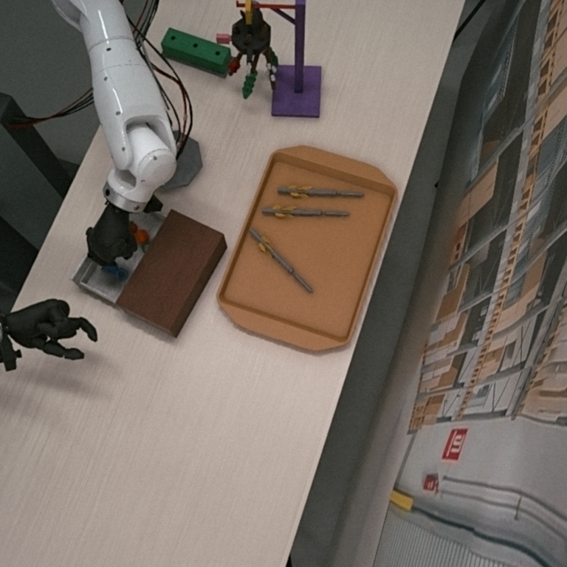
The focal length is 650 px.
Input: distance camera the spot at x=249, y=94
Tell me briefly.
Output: About 1.41m from the camera.
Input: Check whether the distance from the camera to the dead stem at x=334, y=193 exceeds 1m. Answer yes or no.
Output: yes
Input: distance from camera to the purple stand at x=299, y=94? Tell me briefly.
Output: About 1.48m.
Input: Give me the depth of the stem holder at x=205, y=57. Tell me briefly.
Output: Close to 1.48m.
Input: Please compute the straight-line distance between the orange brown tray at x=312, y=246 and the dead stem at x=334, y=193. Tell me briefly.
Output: About 0.13m apart.
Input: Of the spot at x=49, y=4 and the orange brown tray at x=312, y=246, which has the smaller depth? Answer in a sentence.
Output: The orange brown tray at x=312, y=246 sits closer.
